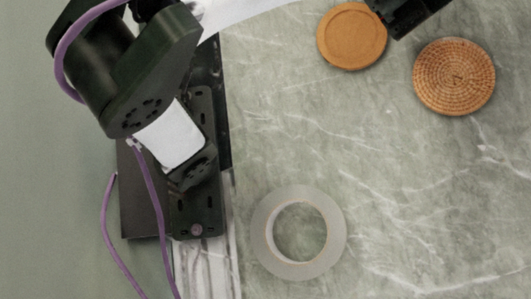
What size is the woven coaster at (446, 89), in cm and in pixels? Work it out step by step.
True span ≈ 10.2 cm
Edges: (411, 76), (494, 76)
Span in the image = 494 - 411 = 83 px
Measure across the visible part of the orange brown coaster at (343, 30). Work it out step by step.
True span ≈ 9.2 cm
Edges: (326, 12), (375, 61)
Span in the image = √((375 - 326)² + (61 - 12)²) = 69 px
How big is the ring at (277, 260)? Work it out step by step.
True span ≈ 11.7 cm
Edges: (263, 198), (332, 267)
Span in the image = √((332 - 263)² + (267 - 198)²) = 98 px
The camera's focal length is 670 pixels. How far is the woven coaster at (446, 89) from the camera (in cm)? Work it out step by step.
Depth = focal length × true span / span in the image = 670 × 10.2 / 83 = 82.3 cm
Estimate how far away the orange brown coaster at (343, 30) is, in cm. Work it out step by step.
Depth = focal length × true span / span in the image = 670 × 9.2 / 69 = 89.3 cm
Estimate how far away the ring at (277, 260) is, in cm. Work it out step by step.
Depth = focal length × true span / span in the image = 670 × 11.7 / 98 = 80.0 cm
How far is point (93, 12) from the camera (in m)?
0.47
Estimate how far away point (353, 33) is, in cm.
88.8
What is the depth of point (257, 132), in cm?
89.9
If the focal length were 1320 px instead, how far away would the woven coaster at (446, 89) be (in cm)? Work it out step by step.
Depth = focal length × true span / span in the image = 1320 × 10.2 / 83 = 162.2 cm
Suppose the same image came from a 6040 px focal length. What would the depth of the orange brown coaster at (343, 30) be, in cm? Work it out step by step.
Depth = focal length × true span / span in the image = 6040 × 9.2 / 69 = 805.3 cm
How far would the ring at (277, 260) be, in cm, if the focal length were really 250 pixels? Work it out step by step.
Depth = focal length × true span / span in the image = 250 × 11.7 / 98 = 29.8 cm
